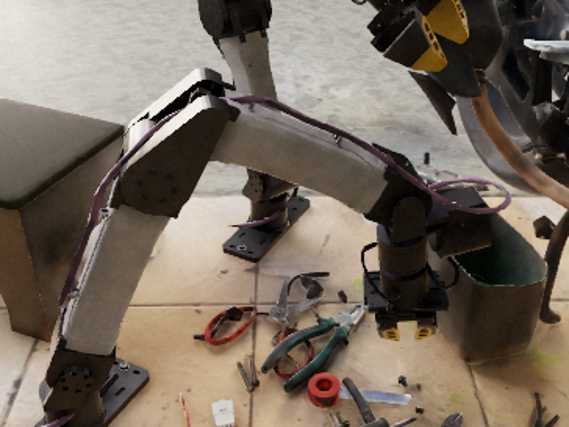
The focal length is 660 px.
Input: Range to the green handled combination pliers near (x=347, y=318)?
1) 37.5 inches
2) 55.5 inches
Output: 1) 37.5 inches
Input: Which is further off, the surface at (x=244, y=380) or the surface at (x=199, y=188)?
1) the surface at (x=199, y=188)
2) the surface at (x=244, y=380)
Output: 1) the surface at (x=199, y=188)
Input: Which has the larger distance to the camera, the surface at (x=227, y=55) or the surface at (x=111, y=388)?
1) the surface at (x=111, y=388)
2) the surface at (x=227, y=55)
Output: 2) the surface at (x=227, y=55)
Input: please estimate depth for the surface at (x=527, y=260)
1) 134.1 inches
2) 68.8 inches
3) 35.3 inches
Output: 3) 35.3 inches
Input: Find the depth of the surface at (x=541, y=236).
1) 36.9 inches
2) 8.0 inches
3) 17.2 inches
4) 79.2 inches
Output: 1) 36.9 inches
